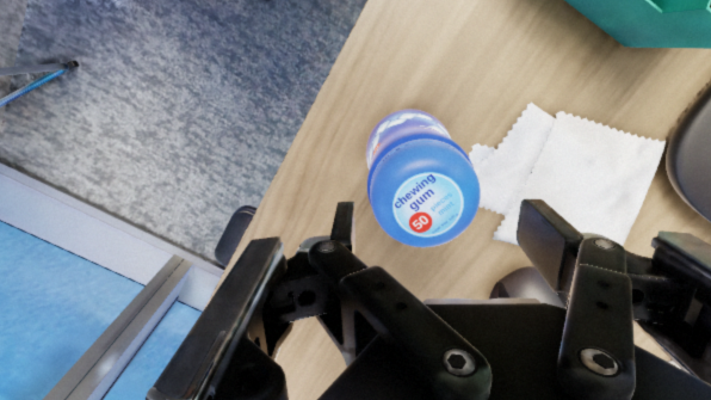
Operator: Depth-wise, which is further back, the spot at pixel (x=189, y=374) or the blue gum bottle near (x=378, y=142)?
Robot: blue gum bottle near (x=378, y=142)
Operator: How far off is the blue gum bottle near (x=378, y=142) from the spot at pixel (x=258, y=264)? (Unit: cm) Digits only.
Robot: 13.5
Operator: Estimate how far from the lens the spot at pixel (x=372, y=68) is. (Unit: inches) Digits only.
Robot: 9.6
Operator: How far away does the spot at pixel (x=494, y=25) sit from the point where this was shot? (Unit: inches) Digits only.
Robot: 9.1
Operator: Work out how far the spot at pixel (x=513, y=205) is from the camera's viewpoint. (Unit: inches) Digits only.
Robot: 10.7
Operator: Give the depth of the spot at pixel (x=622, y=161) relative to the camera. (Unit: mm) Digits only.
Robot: 250
